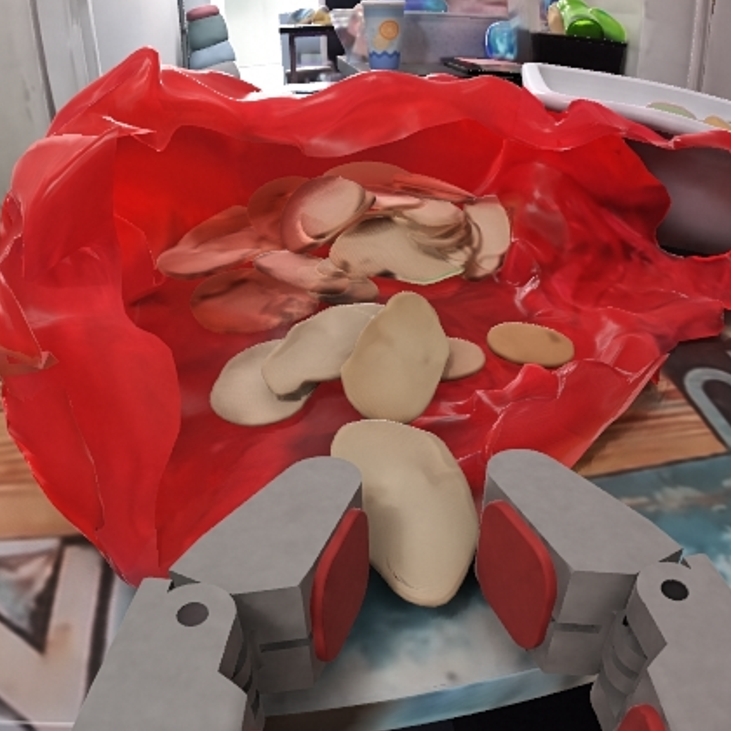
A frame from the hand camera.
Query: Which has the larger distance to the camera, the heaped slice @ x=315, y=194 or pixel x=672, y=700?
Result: Looks like the heaped slice @ x=315, y=194.
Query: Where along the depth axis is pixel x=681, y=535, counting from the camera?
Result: About 16.2 centimeters.
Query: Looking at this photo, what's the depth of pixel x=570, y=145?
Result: Maybe 28.9 centimeters.
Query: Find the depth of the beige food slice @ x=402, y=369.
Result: It's roughly 21.3 centimeters from the lens.
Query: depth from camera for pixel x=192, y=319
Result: It's roughly 27.0 centimeters from the lens.
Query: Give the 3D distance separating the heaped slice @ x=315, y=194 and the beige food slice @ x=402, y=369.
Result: Looks like 13.1 centimeters.
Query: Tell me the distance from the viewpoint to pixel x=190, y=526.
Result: Its depth is about 16.8 centimeters.
